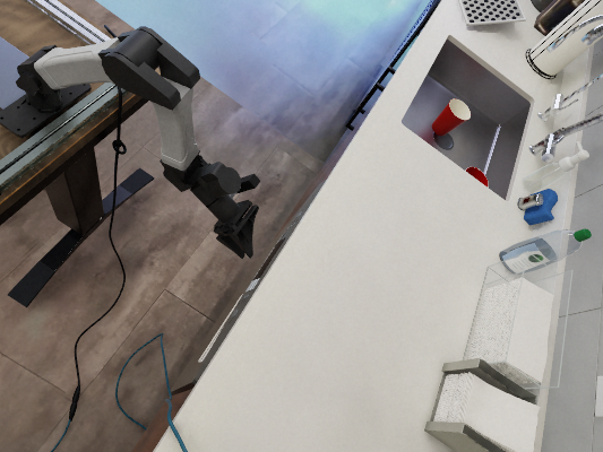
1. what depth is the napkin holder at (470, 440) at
Somewhere near 703 mm.
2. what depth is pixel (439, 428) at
Somewhere near 752 mm.
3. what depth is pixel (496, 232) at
Somewhere near 1097 mm.
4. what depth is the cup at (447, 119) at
Somewhere near 1365 mm.
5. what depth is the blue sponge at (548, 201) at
Somewhere near 1136 mm.
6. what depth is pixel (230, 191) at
Somewhere near 816 mm.
